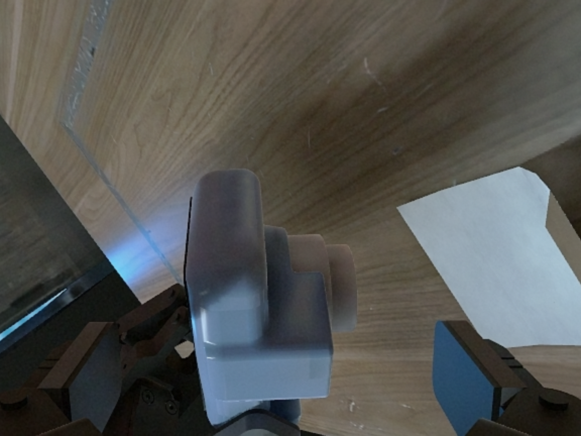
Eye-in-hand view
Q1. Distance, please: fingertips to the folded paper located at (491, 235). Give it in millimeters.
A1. approximately 172 millimeters

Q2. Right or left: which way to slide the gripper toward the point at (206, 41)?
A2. left

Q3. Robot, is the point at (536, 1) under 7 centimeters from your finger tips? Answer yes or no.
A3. no

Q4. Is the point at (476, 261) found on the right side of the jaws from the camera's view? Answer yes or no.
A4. yes

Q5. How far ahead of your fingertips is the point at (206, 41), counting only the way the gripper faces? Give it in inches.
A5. approximately 9.2 inches

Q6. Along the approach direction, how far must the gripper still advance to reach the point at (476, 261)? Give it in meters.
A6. approximately 0.142 meters

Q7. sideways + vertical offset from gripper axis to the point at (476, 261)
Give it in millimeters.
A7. right: 111 millimeters, then down: 18 millimeters

